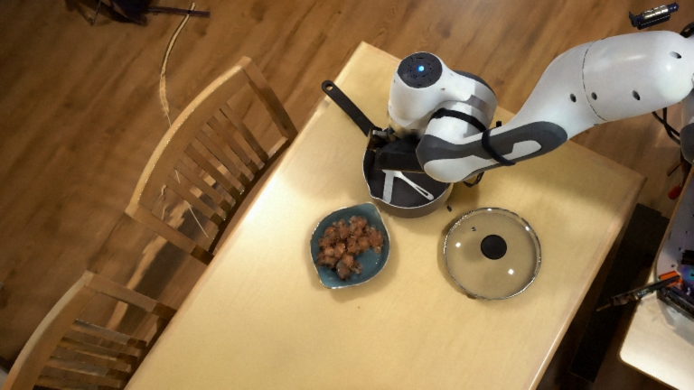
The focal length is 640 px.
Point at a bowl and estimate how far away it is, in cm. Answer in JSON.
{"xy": [374, 264], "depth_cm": 142.3}
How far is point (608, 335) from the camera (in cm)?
196.2
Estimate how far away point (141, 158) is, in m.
2.473
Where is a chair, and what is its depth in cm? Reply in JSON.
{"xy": [230, 81], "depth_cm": 153.8}
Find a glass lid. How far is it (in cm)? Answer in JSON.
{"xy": [506, 257], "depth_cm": 135.0}
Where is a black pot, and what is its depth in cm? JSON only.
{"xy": [400, 199], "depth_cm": 147.1}
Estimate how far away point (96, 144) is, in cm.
251.9
